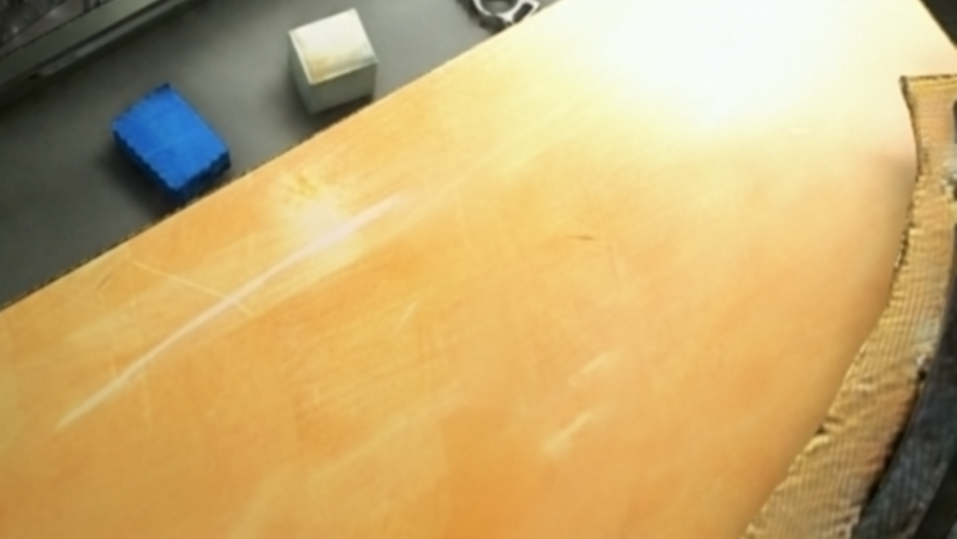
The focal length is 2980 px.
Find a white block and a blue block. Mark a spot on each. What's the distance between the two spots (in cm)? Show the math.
White block: at (327, 75), depth ≈ 184.7 cm
Blue block: at (159, 144), depth ≈ 184.3 cm
Gap across the image ≈ 11.3 cm
Depth gap = 184.7 - 184.3 = 0.4 cm
Distance = sqrt(gap across the image^2 + depth gap^2) = sqrt(11.3^2 + 0.4^2) = 11.3 cm
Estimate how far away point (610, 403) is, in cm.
159.6
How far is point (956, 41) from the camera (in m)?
2.665
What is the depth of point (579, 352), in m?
1.608
